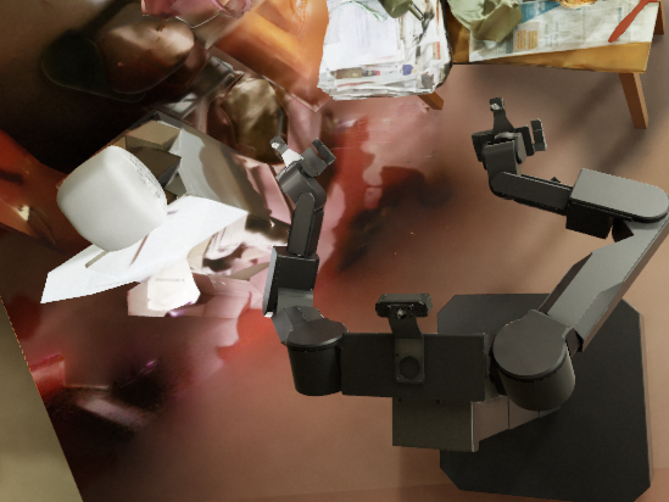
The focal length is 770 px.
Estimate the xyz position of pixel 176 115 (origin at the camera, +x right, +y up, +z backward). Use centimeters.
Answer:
(-69.8, 59.9, -329.5)

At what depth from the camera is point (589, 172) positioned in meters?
1.464

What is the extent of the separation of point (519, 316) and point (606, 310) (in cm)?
110.1

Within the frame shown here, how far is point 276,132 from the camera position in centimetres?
308.1

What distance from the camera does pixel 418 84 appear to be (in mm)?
2058

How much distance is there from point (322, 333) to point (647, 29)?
3.666 feet

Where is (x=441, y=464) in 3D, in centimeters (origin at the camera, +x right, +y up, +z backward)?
(33.3, -67.0, -249.0)

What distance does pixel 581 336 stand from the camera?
1.321m

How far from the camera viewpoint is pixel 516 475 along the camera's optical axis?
2.395 m

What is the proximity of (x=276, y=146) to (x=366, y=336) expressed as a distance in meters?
0.614

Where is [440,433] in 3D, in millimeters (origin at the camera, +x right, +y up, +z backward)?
(191, -332, -1445)

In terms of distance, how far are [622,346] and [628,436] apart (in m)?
0.254

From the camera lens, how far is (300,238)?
1758 mm

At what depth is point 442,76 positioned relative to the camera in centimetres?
205.3

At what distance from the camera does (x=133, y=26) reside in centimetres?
308.0

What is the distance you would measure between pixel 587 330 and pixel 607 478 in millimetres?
1148

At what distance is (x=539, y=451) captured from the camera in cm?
237.4

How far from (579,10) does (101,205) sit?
134.2 cm
